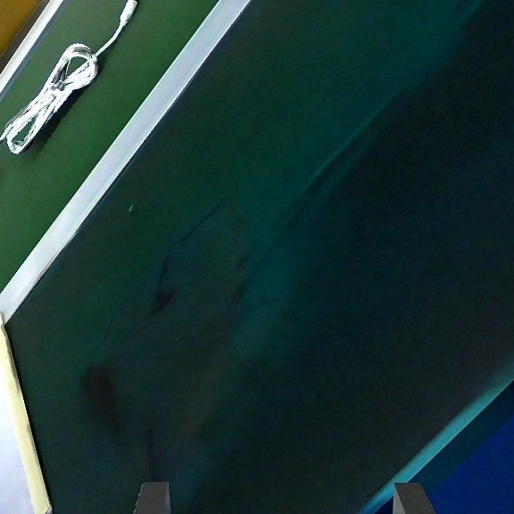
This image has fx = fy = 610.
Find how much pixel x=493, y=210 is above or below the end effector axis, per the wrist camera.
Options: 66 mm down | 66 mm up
66 mm up
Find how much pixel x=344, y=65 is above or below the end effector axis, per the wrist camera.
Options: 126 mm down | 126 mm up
126 mm up
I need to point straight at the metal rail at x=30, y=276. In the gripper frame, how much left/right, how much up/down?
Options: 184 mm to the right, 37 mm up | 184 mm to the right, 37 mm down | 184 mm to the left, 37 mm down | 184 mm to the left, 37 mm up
184 mm to the left, 37 mm down
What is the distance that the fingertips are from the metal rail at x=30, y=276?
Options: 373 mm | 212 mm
373 mm
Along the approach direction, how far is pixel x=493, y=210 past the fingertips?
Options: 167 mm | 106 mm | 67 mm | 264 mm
106 mm
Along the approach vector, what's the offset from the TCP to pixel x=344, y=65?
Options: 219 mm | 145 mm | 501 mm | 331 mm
219 mm
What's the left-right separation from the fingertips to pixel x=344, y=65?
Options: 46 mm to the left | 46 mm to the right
46 mm to the right
